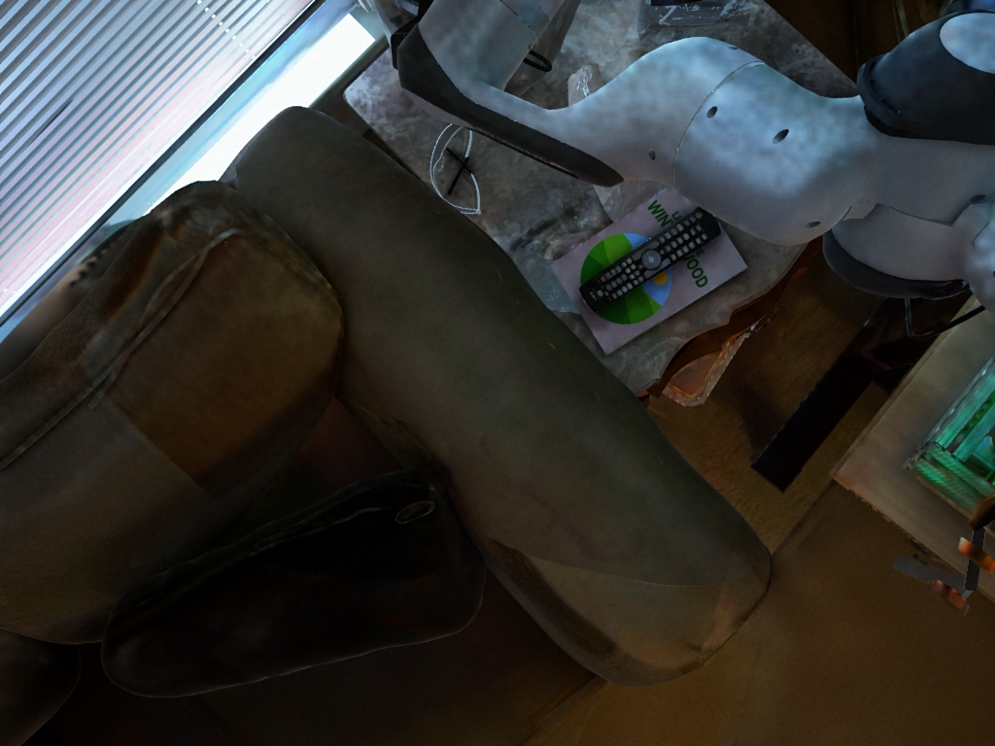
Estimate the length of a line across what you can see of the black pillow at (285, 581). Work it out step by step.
Actual size ≈ 19.5 cm
Edge pixels: (271, 521), (306, 668)
Apparent size = √((306 − 271)² + (668 − 521)²) = 151 px
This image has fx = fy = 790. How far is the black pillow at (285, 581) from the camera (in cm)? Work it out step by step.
Depth = focal length × actual size ÷ apparent size = 790 × 19.5 ÷ 151 = 102.0 cm
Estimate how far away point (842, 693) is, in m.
1.552
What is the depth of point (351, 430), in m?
1.306
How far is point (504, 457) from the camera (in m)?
0.990
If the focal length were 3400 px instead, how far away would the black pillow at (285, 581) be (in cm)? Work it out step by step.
Depth = focal length × actual size ÷ apparent size = 3400 × 19.5 ÷ 151 = 439.1 cm
